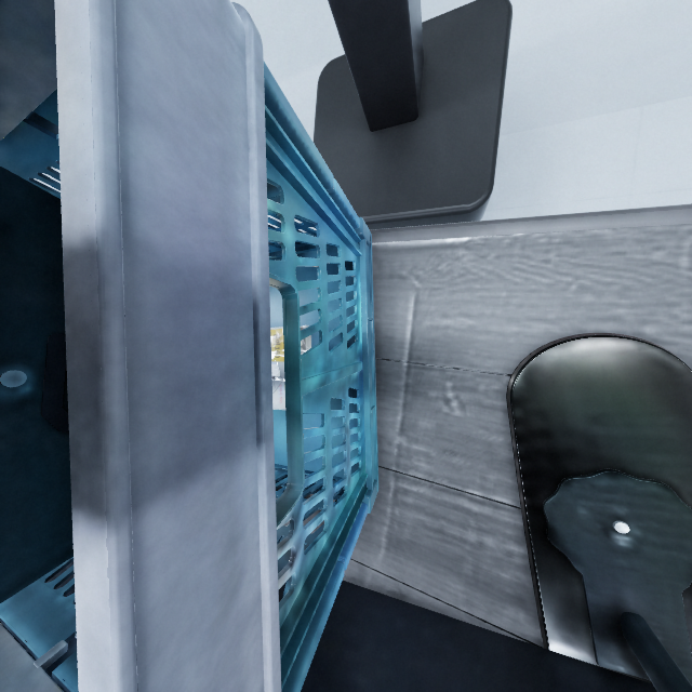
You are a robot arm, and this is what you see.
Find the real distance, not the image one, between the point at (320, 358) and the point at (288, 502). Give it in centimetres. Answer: approx. 5.4 centimetres
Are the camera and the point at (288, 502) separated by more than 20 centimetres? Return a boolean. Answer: false
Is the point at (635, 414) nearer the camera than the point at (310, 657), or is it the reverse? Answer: the point at (310, 657)
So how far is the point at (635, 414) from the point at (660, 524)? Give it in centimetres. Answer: approx. 5.4 centimetres
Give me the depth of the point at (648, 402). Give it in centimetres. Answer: approx. 11.7 centimetres
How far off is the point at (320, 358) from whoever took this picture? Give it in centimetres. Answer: approx. 10.4 centimetres
